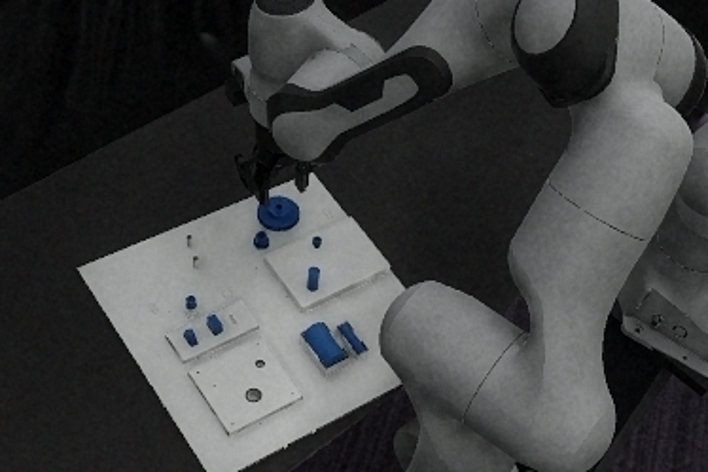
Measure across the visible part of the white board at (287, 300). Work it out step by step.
Real size ≈ 38.1 cm
Endpoints: (145, 377), (380, 252)
Apparent size = √((380 - 145)² + (377 - 252)²) = 266 px
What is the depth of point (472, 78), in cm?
104.6
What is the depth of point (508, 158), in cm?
163.6
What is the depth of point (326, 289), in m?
1.420
